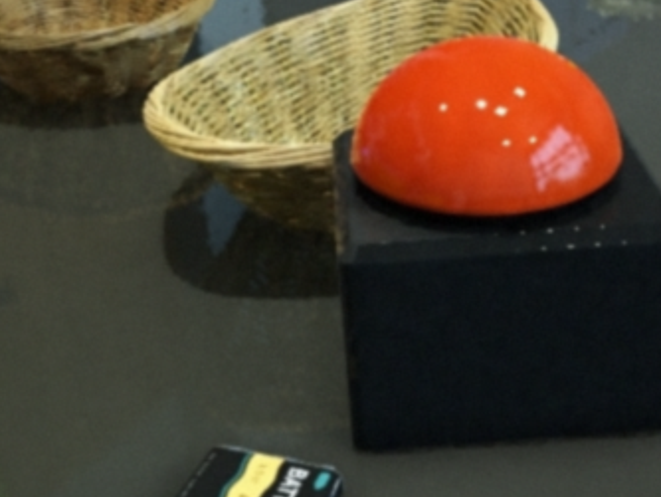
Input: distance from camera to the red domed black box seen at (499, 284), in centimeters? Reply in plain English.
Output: I'd estimate 32.1 cm.
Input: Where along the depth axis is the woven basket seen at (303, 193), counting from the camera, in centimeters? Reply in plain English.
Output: I'd estimate 44.0 cm.
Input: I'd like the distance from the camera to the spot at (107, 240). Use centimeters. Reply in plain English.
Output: It's roughly 49.6 cm from the lens.
